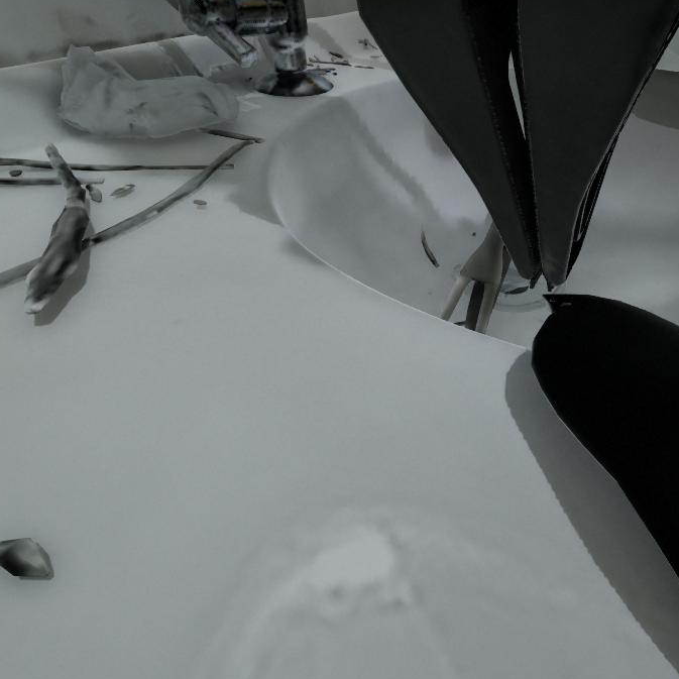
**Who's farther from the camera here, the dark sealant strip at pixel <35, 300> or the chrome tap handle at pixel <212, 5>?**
chrome tap handle

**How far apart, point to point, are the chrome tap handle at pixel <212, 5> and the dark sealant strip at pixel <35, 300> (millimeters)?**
170

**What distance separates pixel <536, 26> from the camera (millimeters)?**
55

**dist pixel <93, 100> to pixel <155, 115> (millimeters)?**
27

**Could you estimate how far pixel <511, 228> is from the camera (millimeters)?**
97

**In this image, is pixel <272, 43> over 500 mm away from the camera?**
nope

